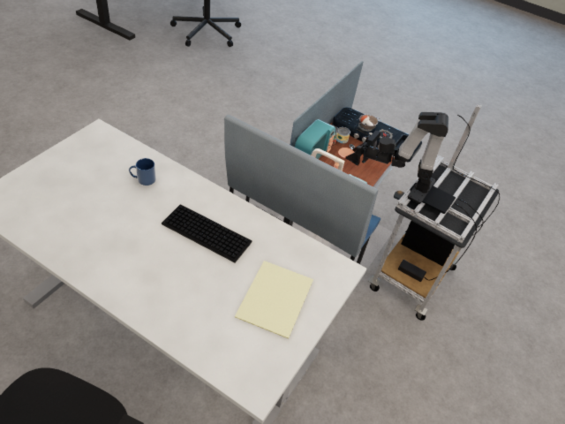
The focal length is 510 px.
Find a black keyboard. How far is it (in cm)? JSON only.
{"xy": [214, 241], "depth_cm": 204.9}
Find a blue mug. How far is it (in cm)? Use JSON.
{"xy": [143, 164], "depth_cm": 224.5}
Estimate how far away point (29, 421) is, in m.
1.753
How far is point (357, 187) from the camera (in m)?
2.146
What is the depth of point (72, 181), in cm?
221.3
